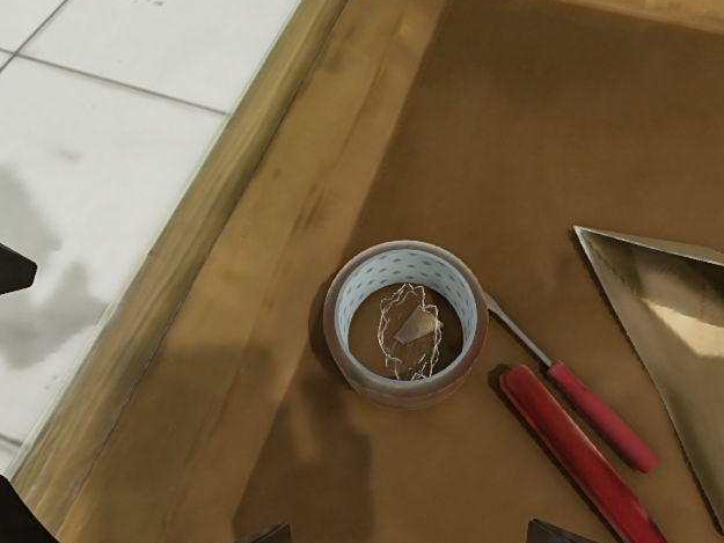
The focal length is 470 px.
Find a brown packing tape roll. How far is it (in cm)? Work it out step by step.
Position in the image: (380, 270)
Edges: (347, 263), (464, 380)
Size in the image = √((464 − 347)² + (380 − 263)²) = 165 px
Real size ≈ 10.2 cm
Distance from the camera = focal length × real size / size in the image = 470 × 10.2 / 165 = 29.1 cm
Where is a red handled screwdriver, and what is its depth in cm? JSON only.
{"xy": [597, 416], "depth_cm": 30.1}
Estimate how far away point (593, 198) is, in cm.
38.4
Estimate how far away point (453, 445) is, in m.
0.306
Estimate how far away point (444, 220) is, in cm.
37.5
